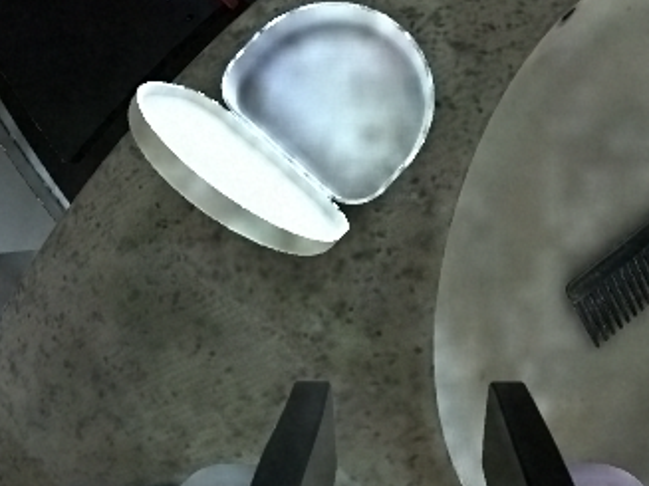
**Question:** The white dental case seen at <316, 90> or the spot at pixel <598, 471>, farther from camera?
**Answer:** The white dental case seen at <316, 90>.

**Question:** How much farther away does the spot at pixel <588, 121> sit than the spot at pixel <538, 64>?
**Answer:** 43 mm.

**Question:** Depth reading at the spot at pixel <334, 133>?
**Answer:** 192 mm.

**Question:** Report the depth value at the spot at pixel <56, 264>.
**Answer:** 206 mm.

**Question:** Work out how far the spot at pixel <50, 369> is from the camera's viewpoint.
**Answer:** 209 mm.

